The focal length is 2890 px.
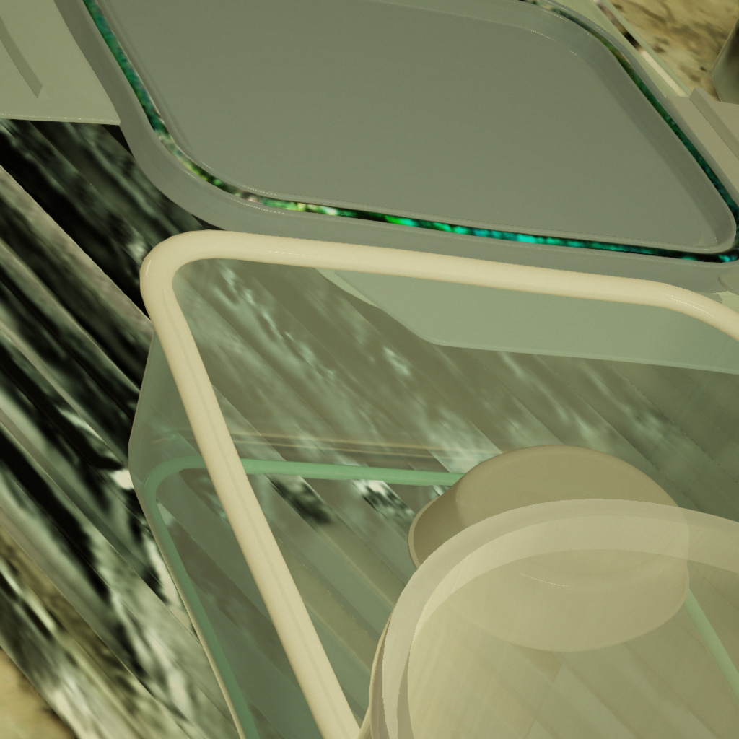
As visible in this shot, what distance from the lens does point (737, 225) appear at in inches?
29.65

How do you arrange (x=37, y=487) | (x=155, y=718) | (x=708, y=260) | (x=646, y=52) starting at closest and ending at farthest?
1. (x=155, y=718)
2. (x=37, y=487)
3. (x=708, y=260)
4. (x=646, y=52)

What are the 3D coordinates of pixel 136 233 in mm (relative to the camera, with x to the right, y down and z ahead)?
(-55, -32, 676)

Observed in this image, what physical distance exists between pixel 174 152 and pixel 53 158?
3.5 cm

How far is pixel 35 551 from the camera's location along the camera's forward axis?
1.897 ft

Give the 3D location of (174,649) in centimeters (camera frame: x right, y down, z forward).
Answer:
(-3.8, 5.4, 56.2)

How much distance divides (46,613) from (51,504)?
0.03 metres

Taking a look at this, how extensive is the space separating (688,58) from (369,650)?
14.56 inches

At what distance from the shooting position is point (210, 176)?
66.8 cm

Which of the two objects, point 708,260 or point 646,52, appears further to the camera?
point 646,52

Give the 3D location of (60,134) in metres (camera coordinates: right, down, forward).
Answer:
(-0.076, -0.057, 0.706)

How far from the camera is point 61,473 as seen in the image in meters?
0.60

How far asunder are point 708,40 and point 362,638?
1.271 ft

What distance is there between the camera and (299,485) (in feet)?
2.04

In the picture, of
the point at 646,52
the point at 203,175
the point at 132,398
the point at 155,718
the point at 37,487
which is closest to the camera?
the point at 155,718

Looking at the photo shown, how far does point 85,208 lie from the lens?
2.221 ft

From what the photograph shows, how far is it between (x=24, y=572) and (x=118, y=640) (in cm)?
2.3

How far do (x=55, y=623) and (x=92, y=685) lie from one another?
0.01 meters

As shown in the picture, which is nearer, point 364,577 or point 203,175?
point 364,577

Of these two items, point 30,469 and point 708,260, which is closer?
point 30,469

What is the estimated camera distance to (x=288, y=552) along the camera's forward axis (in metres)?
0.60

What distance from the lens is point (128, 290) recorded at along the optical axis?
66.6 centimetres

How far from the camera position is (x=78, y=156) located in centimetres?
70.2
